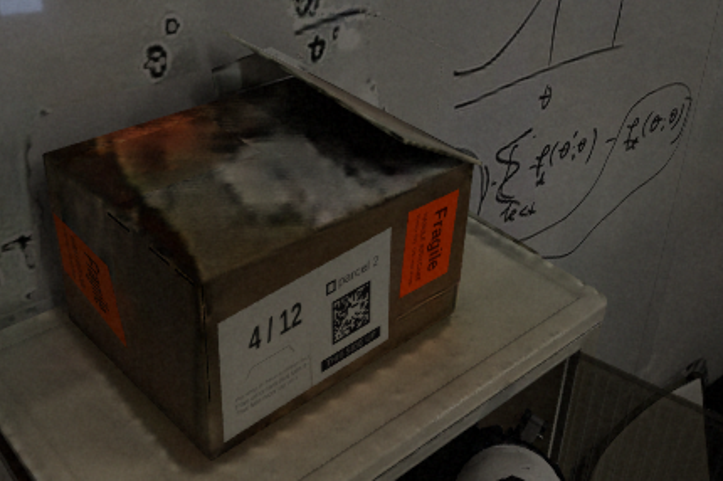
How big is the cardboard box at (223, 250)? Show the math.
True size ≈ 30.2 cm
Opposite edges: (92, 341), (408, 123)
Size in pixels = √((408 − 92)² + (341 − 123)²) = 384 px
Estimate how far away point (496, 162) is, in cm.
112.8
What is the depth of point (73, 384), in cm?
66.1
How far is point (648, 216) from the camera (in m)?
1.495
